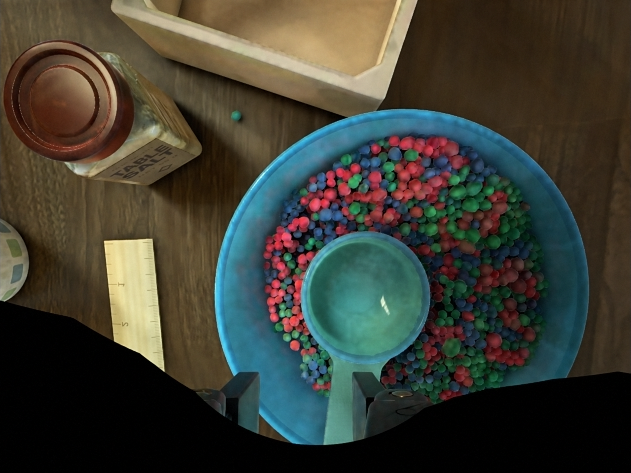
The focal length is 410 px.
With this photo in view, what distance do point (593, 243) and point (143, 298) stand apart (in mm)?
281

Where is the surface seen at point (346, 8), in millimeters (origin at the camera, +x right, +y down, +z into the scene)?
(18, -132, 239)

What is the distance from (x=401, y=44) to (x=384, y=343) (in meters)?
0.141

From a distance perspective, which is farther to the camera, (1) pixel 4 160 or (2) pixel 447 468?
(1) pixel 4 160

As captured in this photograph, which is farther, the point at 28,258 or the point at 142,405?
the point at 28,258

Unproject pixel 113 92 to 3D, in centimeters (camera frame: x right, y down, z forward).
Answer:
(-7.3, -5.2, 15.1)

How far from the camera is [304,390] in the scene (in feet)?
0.736

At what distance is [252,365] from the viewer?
0.679ft

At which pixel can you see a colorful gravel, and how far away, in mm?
[452,258], 216 mm

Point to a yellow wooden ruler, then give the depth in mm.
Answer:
(134, 269), 256 mm

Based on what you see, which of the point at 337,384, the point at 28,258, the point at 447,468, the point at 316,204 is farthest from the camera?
the point at 28,258

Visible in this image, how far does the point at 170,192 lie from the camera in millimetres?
256

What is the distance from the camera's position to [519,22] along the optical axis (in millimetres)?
246

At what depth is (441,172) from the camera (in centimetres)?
20.2

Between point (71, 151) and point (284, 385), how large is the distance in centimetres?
14.7

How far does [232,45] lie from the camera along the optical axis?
0.622ft

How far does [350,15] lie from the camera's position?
0.786 feet

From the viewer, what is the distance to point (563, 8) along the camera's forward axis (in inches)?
9.64

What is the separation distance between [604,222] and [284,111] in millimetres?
208

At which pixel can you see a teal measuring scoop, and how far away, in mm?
[358,286], 223 mm
